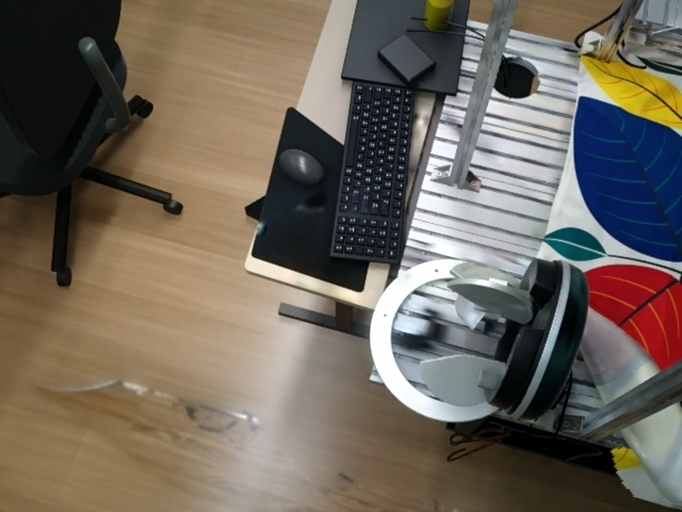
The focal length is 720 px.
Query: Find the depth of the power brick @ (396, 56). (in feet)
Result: 4.7 ft
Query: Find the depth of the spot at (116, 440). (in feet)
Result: 6.2 ft
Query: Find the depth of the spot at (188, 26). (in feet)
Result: 7.9 ft
